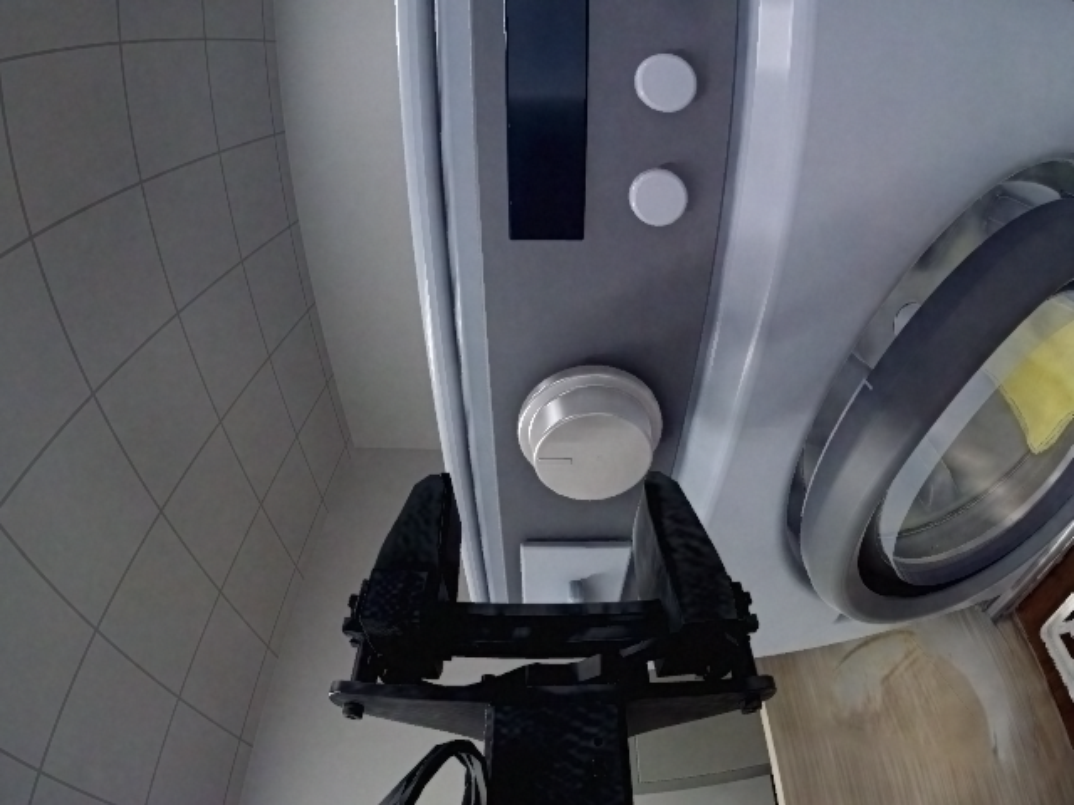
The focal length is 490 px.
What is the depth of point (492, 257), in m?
0.136
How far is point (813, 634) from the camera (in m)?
0.256
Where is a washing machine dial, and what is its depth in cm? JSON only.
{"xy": [566, 436], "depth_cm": 15.1}
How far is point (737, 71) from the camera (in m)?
0.104
